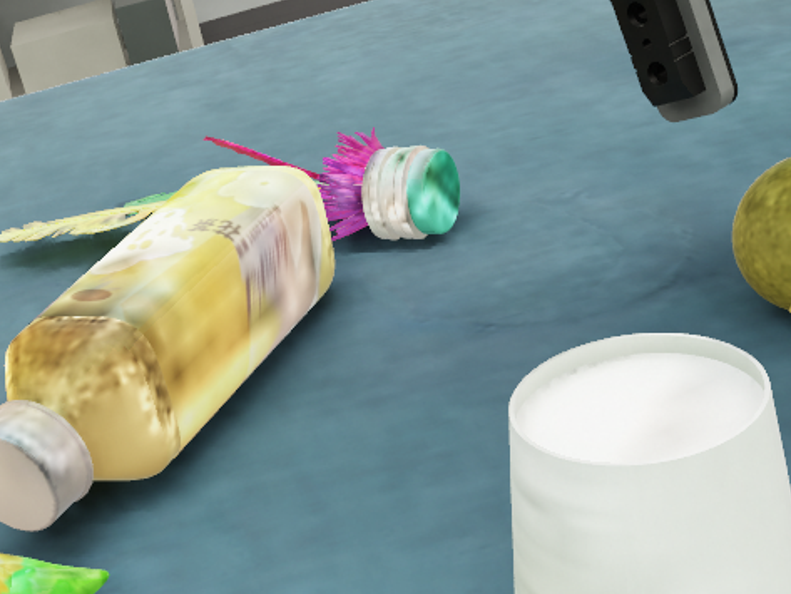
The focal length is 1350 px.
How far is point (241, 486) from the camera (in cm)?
44.8
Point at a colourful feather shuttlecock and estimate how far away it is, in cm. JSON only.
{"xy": [400, 181], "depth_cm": 56.3}
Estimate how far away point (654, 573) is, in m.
0.27
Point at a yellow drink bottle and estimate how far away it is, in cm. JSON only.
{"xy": [224, 230], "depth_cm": 49.1}
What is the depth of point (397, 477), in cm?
43.0
